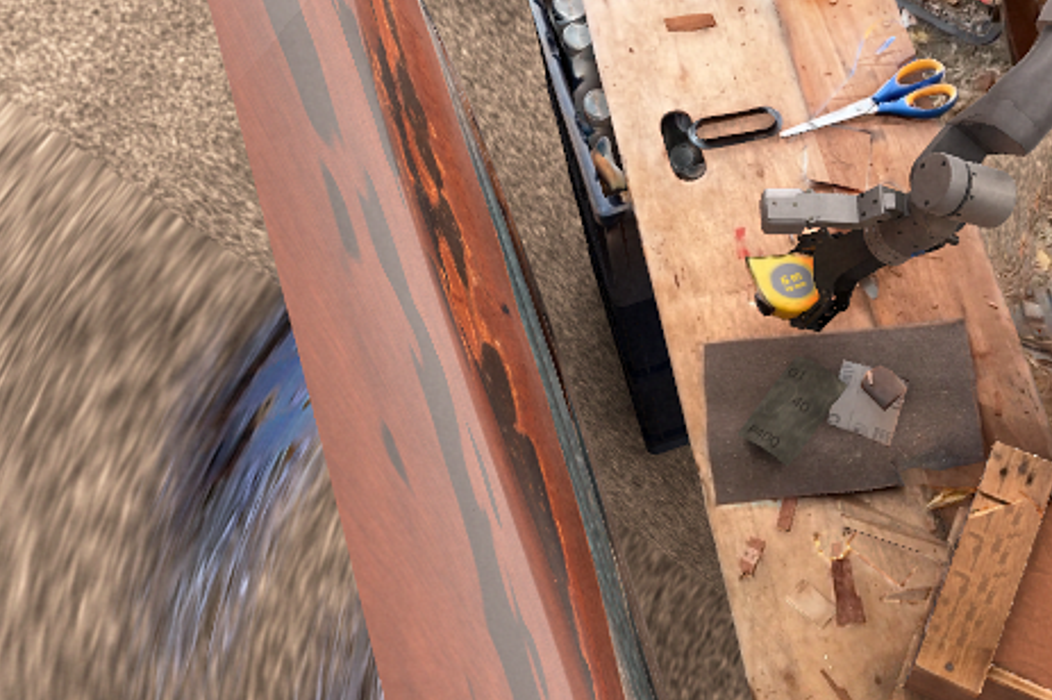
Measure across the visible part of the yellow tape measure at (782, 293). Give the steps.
Physical span ≈ 7.1 cm
Edge pixels: (778, 254), (786, 320)
Span in the image = √((786 − 778)² + (320 − 254)²) = 66 px
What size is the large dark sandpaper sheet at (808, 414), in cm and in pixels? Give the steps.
Physical span ≈ 27.9 cm
Edge pixels: (706, 425), (972, 397)
Span in the image = √((972 − 706)² + (425 − 397)²) = 267 px
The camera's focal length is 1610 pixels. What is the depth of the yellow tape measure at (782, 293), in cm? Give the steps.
Depth = focal length × physical span ÷ span in the image = 1610 × 7.1 ÷ 66 = 173.2 cm
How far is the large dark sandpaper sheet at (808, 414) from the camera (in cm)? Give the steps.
Depth = focal length × physical span ÷ span in the image = 1610 × 27.9 ÷ 267 = 168.2 cm
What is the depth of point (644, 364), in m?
2.372
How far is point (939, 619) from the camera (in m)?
1.392
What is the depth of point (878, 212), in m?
1.549
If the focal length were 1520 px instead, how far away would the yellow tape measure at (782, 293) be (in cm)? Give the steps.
Depth = focal length × physical span ÷ span in the image = 1520 × 7.1 ÷ 66 = 163.5 cm
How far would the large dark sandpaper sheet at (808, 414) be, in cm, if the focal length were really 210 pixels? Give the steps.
Depth = focal length × physical span ÷ span in the image = 210 × 27.9 ÷ 267 = 21.9 cm
